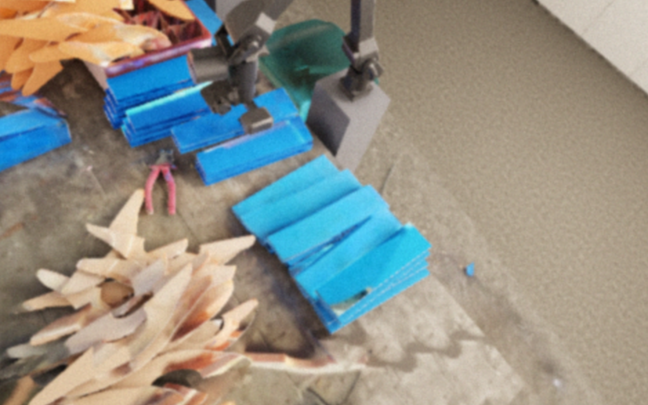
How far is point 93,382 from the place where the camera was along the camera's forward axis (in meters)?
0.693

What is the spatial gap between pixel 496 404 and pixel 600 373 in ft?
3.692

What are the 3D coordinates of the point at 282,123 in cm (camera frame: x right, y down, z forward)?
(-10.6, -20.1, 107.6)

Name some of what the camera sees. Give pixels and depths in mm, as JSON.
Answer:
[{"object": "blue rectangular slab", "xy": [178, 67], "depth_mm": 1031}, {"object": "blue strip", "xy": [54, 136], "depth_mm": 955}]

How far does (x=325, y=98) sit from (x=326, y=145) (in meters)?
0.144

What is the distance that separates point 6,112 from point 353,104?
32.04 inches

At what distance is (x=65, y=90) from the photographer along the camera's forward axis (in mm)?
1042

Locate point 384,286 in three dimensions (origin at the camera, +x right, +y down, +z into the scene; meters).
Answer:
(0.133, 0.184, 0.919)

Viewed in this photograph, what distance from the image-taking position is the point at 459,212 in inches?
76.27

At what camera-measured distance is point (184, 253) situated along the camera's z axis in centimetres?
86.9

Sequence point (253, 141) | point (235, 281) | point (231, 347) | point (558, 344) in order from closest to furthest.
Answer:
point (231, 347) → point (235, 281) → point (253, 141) → point (558, 344)

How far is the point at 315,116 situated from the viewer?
3.750ft

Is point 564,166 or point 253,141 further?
point 564,166

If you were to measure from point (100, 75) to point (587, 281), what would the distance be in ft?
6.745

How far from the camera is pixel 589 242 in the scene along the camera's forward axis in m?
2.014

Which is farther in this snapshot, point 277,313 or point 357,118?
point 357,118

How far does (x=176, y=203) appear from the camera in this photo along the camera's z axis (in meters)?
0.959

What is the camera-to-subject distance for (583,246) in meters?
1.994
